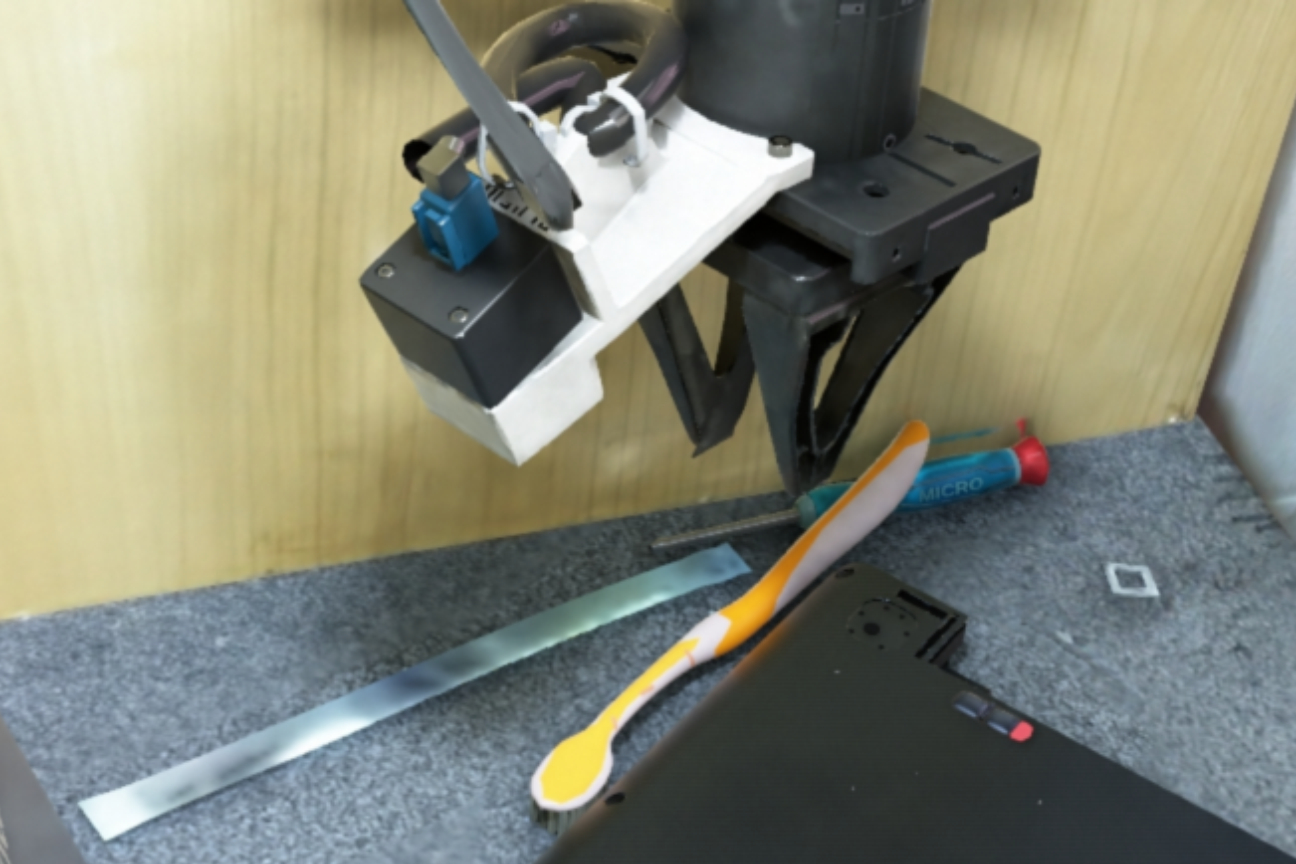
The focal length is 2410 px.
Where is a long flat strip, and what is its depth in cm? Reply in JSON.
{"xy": [116, 809], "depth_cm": 60.9}
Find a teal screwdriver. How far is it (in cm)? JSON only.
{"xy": [972, 480], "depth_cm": 74.8}
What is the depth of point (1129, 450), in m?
0.79
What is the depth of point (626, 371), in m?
0.68
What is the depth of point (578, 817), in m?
0.62
